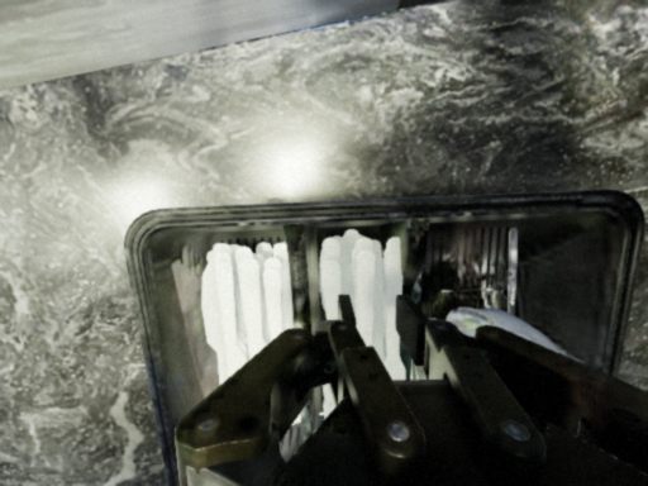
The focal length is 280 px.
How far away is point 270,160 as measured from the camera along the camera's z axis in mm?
233

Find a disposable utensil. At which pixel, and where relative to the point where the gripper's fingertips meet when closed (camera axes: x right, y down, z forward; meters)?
(276, 310), offset (-0.065, 0.012, 0.049)

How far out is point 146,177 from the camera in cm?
23.6

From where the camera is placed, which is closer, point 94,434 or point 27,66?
point 94,434

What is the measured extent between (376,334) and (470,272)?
0.10 meters

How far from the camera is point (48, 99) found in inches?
8.81

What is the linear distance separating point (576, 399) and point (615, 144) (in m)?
0.26

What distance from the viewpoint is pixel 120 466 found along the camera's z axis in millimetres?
292

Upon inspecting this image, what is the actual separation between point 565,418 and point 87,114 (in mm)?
337

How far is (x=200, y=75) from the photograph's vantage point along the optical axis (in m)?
0.22

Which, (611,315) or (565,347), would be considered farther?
(565,347)

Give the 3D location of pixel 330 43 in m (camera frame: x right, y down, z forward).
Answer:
(0.005, -0.153, 0.216)

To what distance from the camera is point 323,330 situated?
0.416 ft

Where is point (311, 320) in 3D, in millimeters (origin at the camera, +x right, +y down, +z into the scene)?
(-9, 60, 219)

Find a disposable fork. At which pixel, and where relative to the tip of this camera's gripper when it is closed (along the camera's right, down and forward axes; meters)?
(362, 292), offset (-0.002, -0.006, 0.027)

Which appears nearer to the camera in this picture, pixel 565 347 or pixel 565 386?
pixel 565 386

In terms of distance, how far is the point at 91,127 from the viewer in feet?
0.75

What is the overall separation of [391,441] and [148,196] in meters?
0.26

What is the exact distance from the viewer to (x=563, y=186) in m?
0.24
